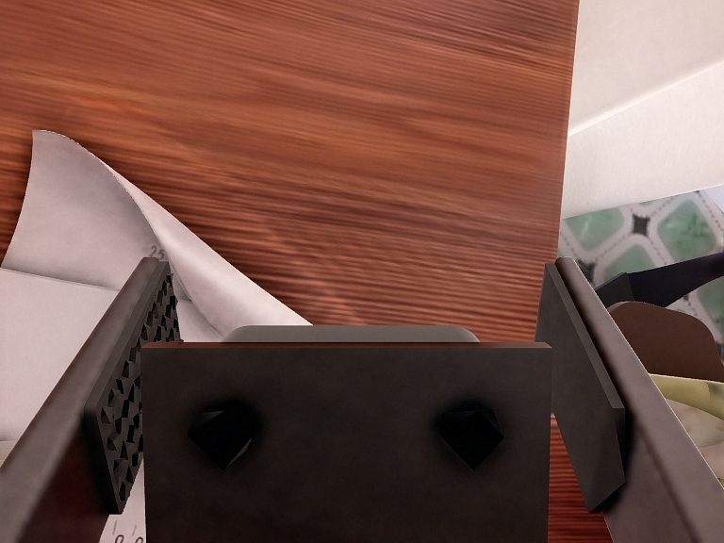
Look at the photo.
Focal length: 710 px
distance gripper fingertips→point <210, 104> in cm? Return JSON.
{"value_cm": 17.2}
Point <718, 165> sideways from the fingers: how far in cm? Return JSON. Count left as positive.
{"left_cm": -25.1}
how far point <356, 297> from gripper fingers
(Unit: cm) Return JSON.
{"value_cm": 15.4}
